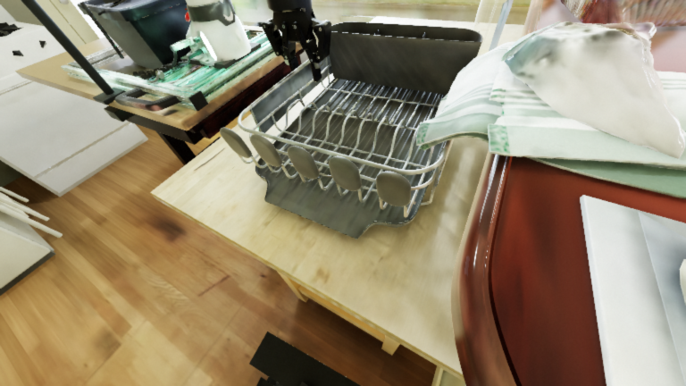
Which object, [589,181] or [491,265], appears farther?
[589,181]

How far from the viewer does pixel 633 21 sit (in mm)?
353

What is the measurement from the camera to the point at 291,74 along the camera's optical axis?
46.3 cm

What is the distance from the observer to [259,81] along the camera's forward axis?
0.826m

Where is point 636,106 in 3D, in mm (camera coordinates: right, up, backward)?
(247, 73, -203)

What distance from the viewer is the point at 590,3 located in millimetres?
357

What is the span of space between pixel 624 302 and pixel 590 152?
126 mm

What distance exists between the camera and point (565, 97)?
0.230 m

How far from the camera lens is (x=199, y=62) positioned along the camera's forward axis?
0.767 metres

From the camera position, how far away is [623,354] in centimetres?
12.4

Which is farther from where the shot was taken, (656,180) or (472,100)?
(472,100)

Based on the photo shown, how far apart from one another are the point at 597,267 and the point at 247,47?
0.928 meters

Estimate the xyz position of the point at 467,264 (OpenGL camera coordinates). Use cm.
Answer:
(8.9, -5.1, -17.1)

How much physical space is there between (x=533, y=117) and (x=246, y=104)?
0.804m

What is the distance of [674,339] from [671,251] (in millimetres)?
59

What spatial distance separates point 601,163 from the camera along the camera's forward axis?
0.204 m

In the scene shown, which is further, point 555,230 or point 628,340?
point 555,230
